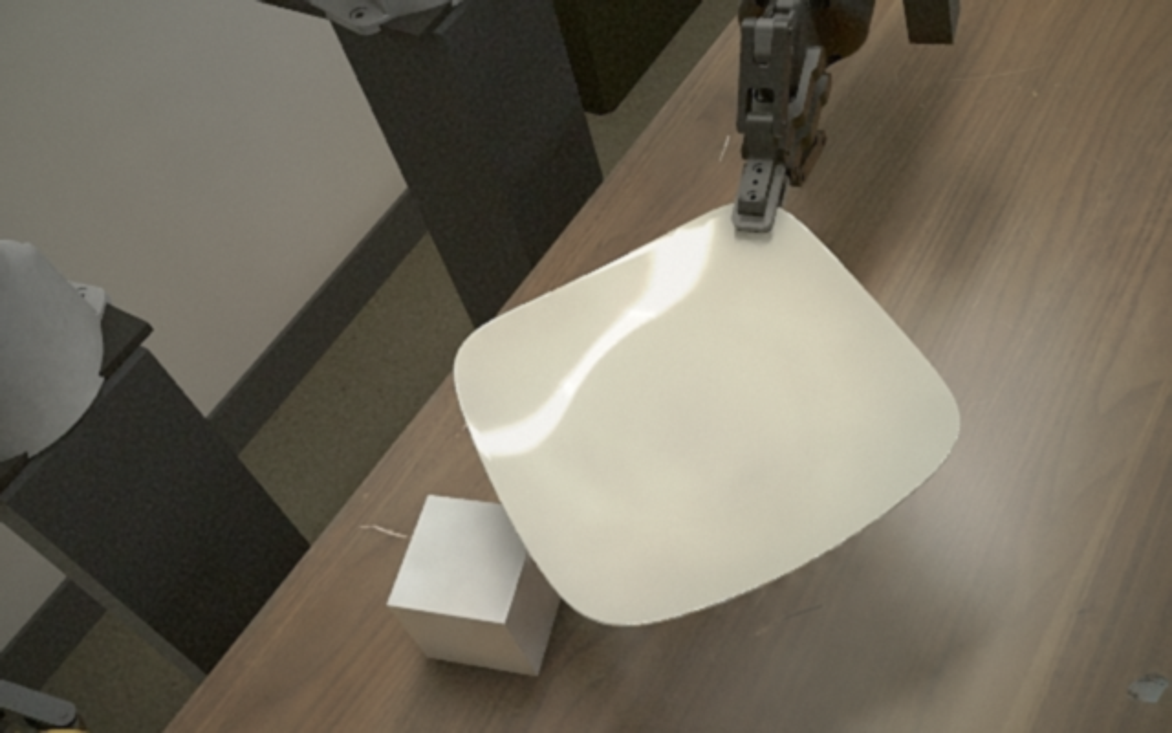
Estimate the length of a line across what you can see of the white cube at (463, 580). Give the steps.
Actual size ≈ 9.0 cm
Edge pixels: (403, 562), (557, 608)
Size in the image = √((557 − 403)² + (608 − 562)²) = 161 px
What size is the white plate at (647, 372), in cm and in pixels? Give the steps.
Actual size ≈ 21.2 cm
Edge pixels: (507, 513), (893, 320)
Size in the image = √((893 − 507)² + (513 − 320)²) = 432 px
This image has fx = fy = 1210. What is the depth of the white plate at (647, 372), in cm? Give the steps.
Distance = focal length × actual size ÷ size in the image = 1210 × 21.2 ÷ 432 = 59.4 cm
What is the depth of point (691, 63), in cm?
226.5
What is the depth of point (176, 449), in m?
0.92
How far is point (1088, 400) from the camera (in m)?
0.67
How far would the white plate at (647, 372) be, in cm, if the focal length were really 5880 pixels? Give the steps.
Distance = focal length × actual size ÷ size in the image = 5880 × 21.2 ÷ 432 = 288.6 cm
